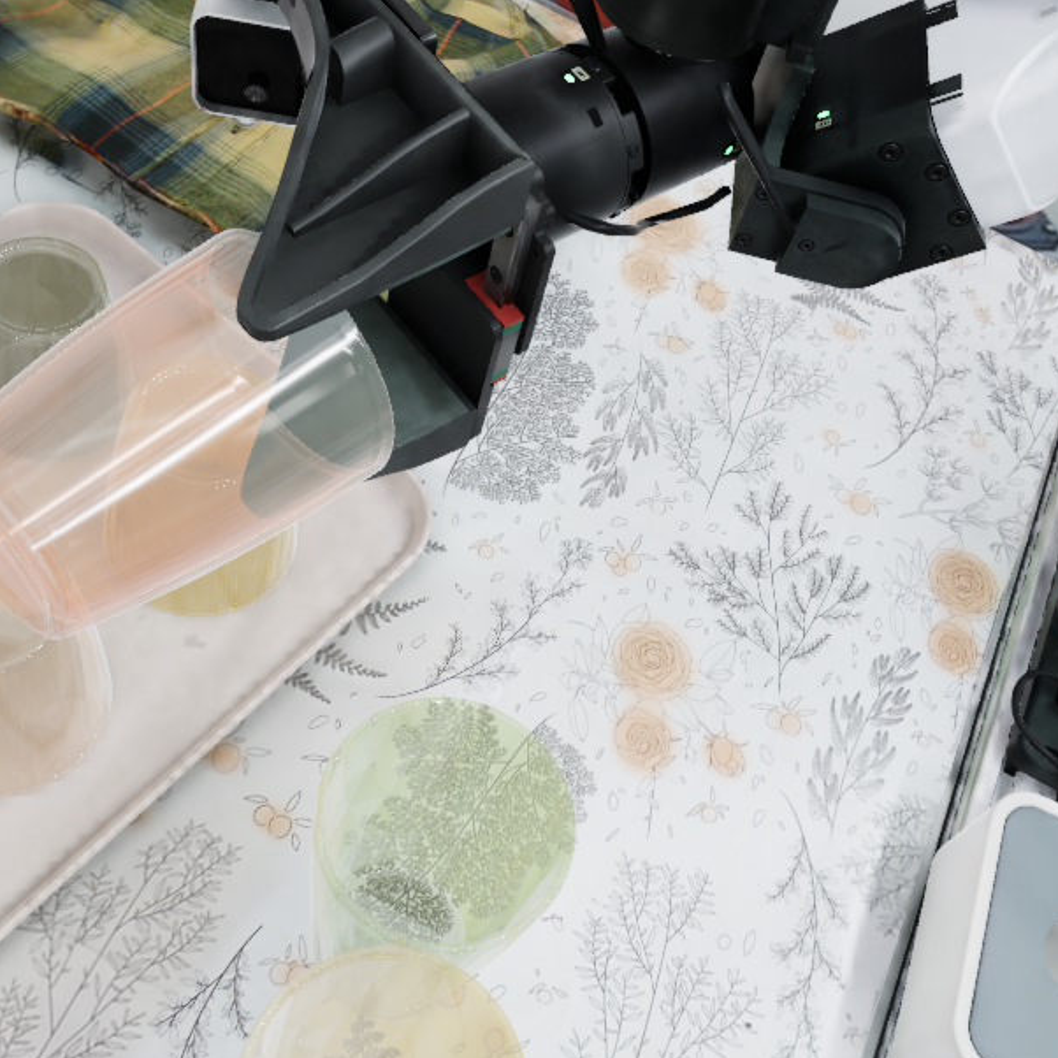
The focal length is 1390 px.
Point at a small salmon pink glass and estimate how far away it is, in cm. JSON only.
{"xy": [60, 473], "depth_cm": 31.9}
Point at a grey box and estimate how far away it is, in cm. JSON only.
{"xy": [935, 1007], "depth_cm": 54.9}
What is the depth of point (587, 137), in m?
0.43
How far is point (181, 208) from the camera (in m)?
0.69
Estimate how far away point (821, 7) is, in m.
0.41
